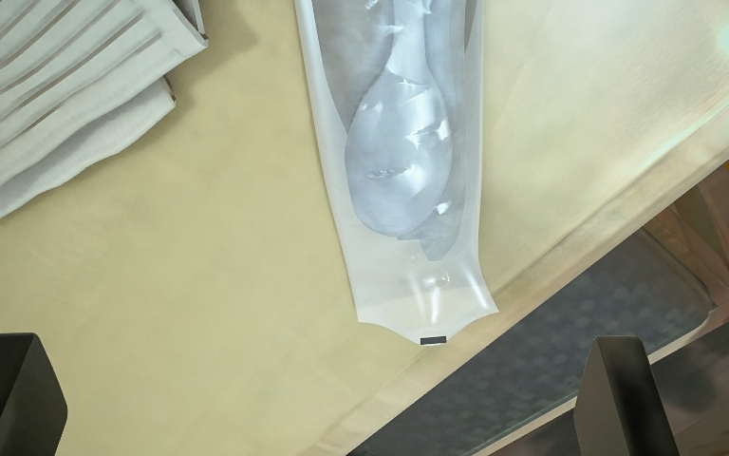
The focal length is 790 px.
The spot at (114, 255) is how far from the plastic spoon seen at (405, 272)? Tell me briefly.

About 103 mm, straight-line.

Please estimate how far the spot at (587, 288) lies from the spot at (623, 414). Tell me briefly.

About 632 mm.

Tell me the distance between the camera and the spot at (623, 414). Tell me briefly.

Around 109 mm.

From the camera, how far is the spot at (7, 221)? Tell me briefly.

About 267 mm from the camera.

